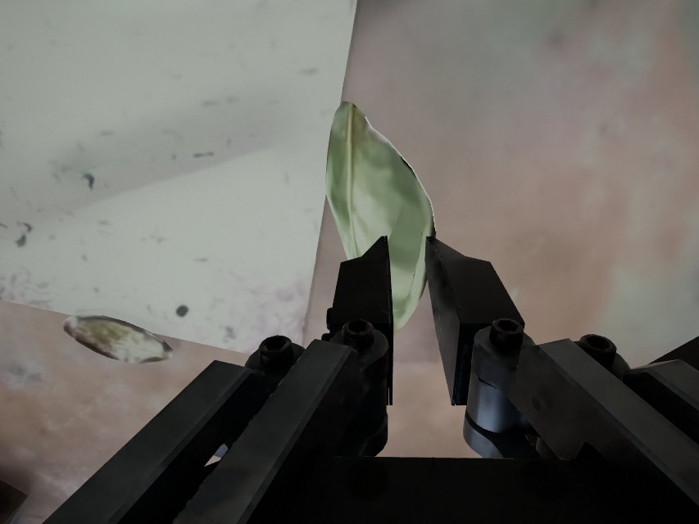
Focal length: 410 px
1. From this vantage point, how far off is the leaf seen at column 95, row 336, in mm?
253 mm
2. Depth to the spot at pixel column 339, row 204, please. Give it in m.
0.148 m
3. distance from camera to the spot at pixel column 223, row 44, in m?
0.176 m
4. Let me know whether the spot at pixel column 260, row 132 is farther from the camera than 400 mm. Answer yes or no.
no
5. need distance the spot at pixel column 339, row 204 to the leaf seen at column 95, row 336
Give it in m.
0.193 m
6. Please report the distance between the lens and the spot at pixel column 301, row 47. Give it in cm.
17.2 cm
